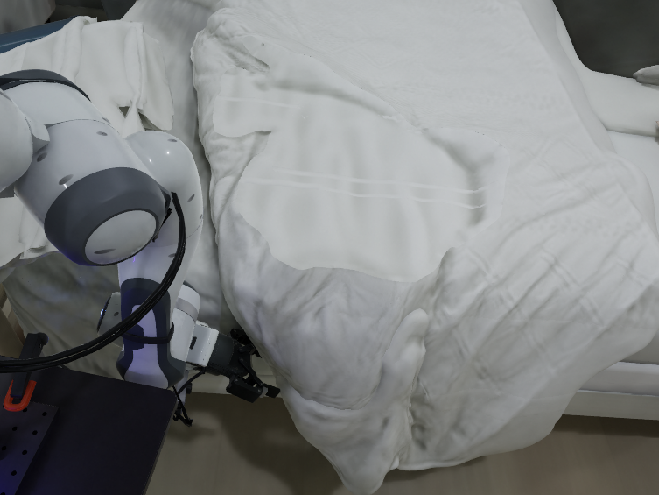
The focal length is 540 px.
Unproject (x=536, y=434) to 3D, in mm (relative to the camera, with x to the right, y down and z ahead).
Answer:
(456, 412, 1185)

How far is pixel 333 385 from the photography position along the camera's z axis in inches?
37.82

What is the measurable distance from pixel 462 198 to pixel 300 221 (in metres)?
0.343

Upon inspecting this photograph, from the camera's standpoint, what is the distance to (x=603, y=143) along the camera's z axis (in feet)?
4.435

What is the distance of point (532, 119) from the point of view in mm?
1371

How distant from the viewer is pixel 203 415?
149.7 cm

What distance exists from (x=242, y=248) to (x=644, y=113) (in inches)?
47.21

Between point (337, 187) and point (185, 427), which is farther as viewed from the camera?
point (185, 427)

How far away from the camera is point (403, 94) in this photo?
1375 mm

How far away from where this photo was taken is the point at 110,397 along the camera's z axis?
73.1 cm

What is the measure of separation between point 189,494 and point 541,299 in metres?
0.986

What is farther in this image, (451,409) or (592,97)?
(592,97)

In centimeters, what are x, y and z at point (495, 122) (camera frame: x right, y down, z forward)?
(41.7, -31.4, 134.1)

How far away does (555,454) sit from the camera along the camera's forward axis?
5.129ft

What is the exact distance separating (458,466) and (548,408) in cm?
47.5

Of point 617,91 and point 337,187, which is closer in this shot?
point 337,187

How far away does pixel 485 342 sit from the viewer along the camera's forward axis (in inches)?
40.58
